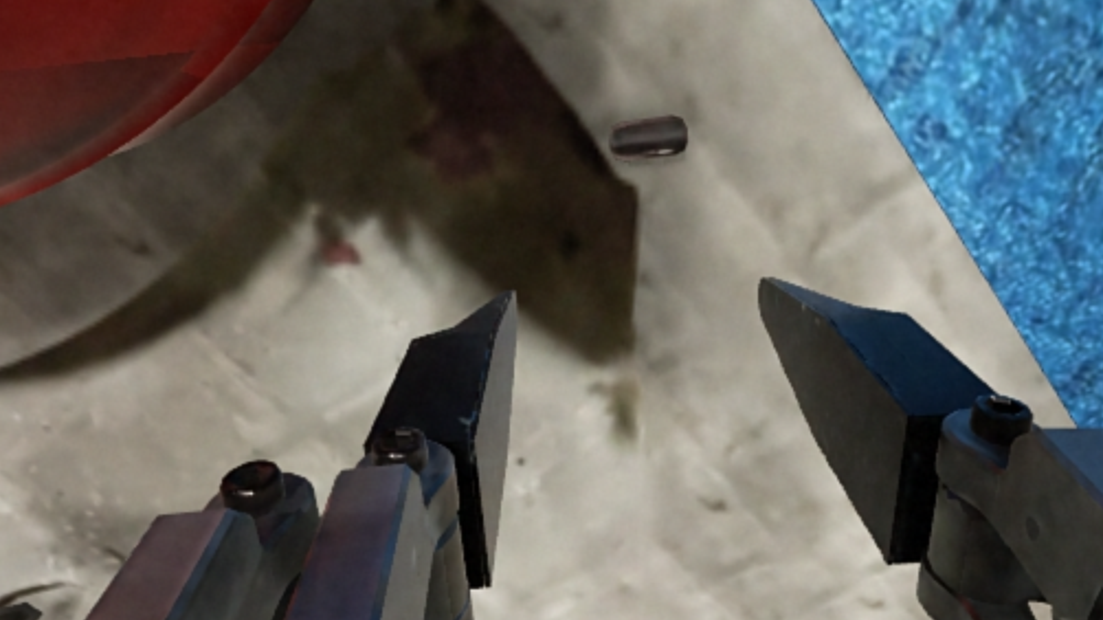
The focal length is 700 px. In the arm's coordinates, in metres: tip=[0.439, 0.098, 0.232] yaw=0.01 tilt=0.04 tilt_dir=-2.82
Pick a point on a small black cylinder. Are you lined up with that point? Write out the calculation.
Small black cylinder: pixel (651, 135)
Where the gripper would land: (608, 108)
Error right in the picture ≈ 0.022 m
Error up in the picture ≈ -0.013 m
Picture right, in the arm's axes = (cos(yaw), sin(yaw)) = (cos(0.01), sin(0.01)) = (1.000, 0.010)
Picture up, in the arm's axes = (-sin(yaw), cos(yaw)) = (-0.010, 1.000)
Move = error right * picture right + error up * picture up = 0.022 * (1.000, 0.010) + (-0.013) * (-0.010, 1.000) = (0.022, -0.013) m
New position = tip + move = (0.439, 0.098) + (0.022, -0.013) = (0.461, 0.085) m
Distance to move = sqrt(0.022^2 + (-0.013)^2) = 0.026 m
Lined up (within 0.02 m)? 0.026 >= 0.02, so no
